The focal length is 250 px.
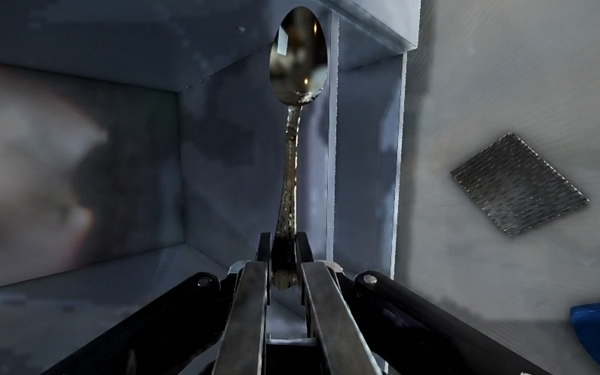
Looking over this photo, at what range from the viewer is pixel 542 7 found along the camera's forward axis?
24.6 cm

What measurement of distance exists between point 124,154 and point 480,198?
43.1 cm

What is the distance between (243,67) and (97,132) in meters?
0.213

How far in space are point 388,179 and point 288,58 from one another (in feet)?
0.572

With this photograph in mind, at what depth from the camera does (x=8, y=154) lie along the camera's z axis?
23.8 cm

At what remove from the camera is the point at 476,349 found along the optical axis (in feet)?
0.243

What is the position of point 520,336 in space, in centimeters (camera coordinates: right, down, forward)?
(21.6, 15.0, 27.2)

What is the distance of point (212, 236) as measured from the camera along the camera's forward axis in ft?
1.058

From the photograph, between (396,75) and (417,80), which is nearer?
(396,75)

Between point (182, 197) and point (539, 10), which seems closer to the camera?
point (539, 10)

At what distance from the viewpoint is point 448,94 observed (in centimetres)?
29.7

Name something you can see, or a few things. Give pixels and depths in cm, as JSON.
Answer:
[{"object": "spoon", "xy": [307, 70], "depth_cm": 14.3}, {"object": "heat sink", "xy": [521, 206], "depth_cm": 26.1}]

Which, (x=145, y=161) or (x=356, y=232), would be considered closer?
(x=356, y=232)

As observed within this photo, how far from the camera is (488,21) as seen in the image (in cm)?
27.0

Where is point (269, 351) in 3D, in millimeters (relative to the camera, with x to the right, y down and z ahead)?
(-10, 48, 71)

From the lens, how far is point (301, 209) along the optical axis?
0.207 meters

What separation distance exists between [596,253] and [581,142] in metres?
0.093

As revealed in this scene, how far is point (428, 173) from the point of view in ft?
1.039
